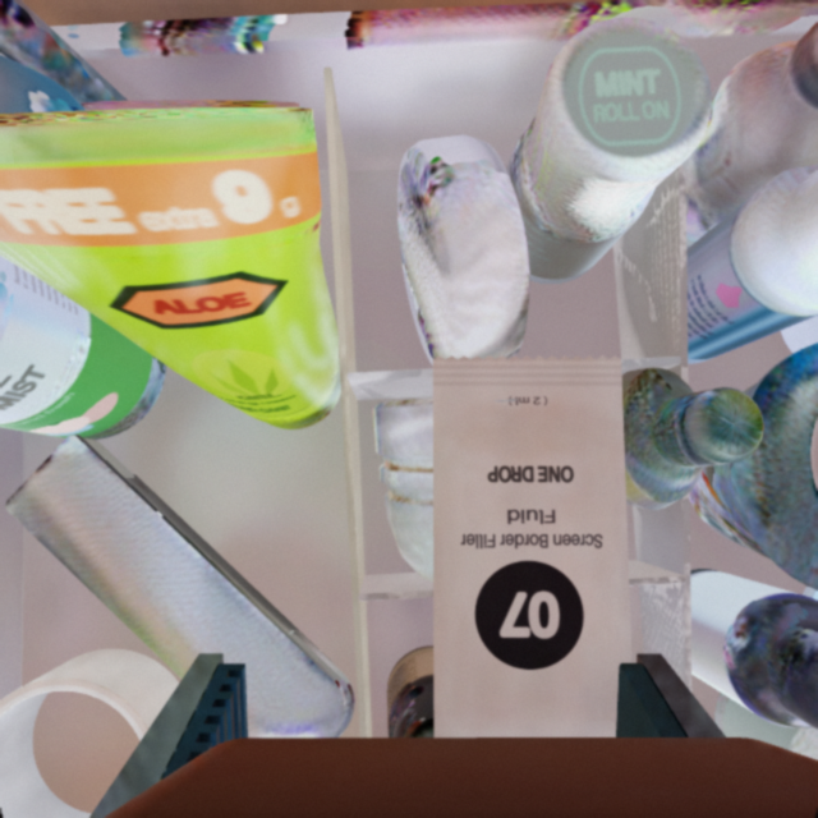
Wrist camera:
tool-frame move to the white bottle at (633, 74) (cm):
right: 3.9, up: 10.2 and forward: 4.6
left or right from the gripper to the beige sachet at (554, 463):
right
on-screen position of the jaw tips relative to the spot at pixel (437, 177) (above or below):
below
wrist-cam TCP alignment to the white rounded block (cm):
right: 0.5 and up: 7.9
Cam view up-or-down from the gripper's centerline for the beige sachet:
up
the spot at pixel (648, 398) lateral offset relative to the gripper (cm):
right: 4.9
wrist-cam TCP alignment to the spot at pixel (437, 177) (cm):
right: 0.3 and up: 8.6
